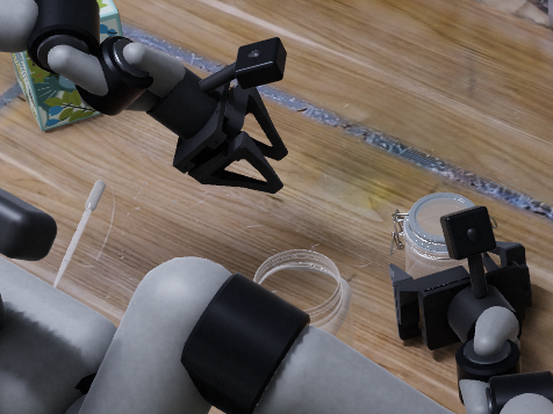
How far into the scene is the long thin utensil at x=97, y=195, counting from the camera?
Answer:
1.77 metres.
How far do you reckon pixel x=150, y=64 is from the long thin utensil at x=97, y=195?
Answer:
0.31 metres.
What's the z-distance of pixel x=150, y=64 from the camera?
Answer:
1.49 metres.
